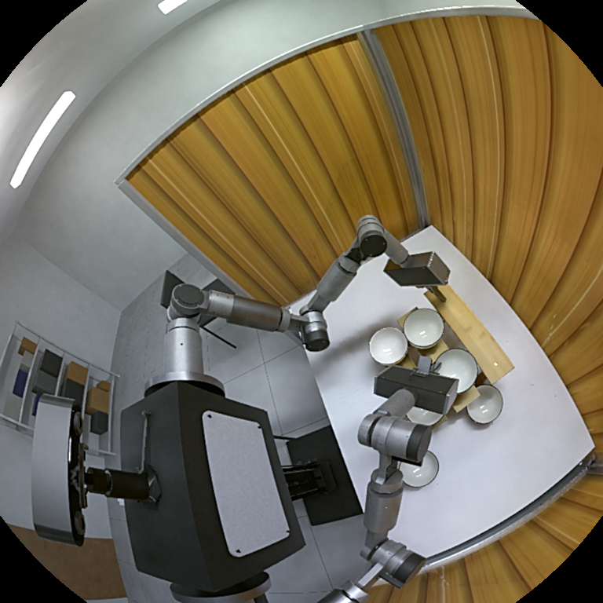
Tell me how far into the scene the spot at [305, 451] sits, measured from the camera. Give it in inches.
45.8 in from the camera.
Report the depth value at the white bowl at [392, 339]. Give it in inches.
Looks like 29.2 in.
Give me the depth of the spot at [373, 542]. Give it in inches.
It's about 11.4 in away.
